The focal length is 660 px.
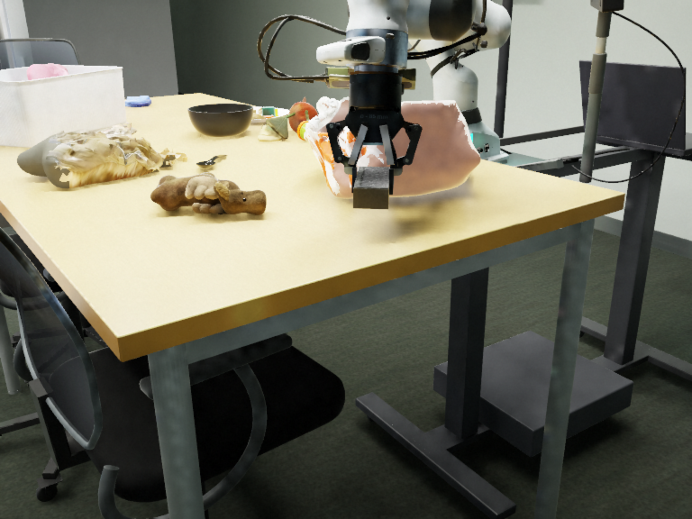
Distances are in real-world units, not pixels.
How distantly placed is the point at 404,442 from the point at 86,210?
1272mm

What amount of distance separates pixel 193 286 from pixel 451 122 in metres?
0.559

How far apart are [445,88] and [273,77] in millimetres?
778

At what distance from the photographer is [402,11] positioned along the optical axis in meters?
0.910

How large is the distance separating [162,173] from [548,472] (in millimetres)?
1004

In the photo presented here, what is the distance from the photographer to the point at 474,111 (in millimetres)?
1658

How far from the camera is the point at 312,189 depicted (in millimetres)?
1227

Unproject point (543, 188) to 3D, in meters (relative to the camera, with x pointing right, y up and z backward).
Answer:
(0.364, 0.130, -1.217)

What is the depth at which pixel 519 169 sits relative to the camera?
4.443 ft

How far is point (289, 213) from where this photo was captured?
108.7 cm

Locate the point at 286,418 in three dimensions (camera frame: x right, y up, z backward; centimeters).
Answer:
(-10.2, -27.4, -113.9)

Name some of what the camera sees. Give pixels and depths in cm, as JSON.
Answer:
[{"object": "brown toy", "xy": [171, 189], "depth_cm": 107.1}, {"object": "dark grey block", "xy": [369, 177], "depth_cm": 96.9}, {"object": "black bowl", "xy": [230, 115], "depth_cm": 167.0}, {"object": "red round plush toy", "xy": [304, 113], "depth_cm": 170.9}]

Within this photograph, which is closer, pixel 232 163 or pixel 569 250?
pixel 569 250

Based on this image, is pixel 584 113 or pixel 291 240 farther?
pixel 584 113

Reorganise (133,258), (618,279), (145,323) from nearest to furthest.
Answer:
(145,323) < (133,258) < (618,279)

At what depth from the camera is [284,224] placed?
103.4 cm

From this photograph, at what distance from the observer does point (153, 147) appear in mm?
1603

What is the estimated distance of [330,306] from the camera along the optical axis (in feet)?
2.892
